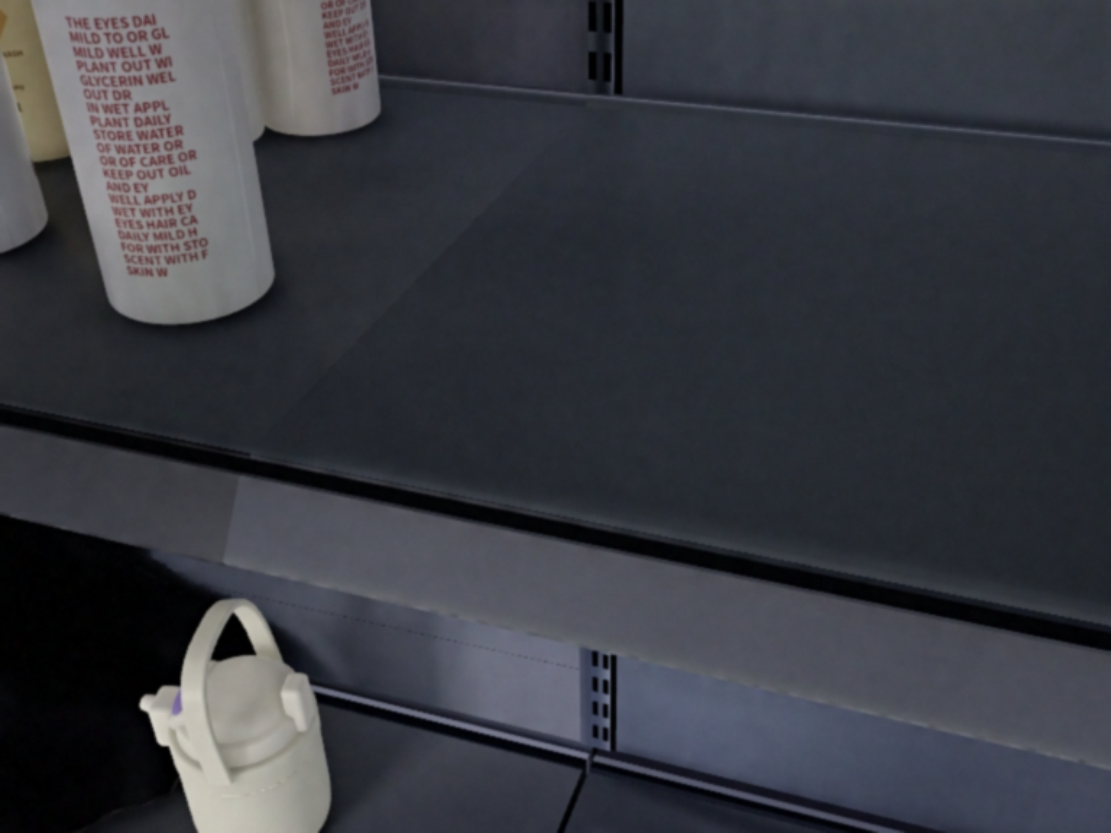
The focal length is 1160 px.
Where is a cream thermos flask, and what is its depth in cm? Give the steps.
Position in the image: (264, 731)
Opposite edges: (173, 760), (314, 695)
Size in pixels = √((314 - 173)² + (760 - 695)²) = 155 px
Real size ≈ 9.6 cm
Depth = focal length × real size / size in pixels = 1160 × 9.6 / 155 = 71.8 cm
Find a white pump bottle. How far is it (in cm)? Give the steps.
Position in the image: (172, 104)
Opposite edges: (74, 168), (251, 138)
Size in pixels = √((251 - 74)² + (168 - 138)²) = 180 px
Real size ≈ 5.7 cm
Depth = focal length × real size / size in pixels = 1160 × 5.7 / 180 = 36.7 cm
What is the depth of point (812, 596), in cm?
29.0
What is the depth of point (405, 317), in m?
0.403
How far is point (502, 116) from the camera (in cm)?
57.1
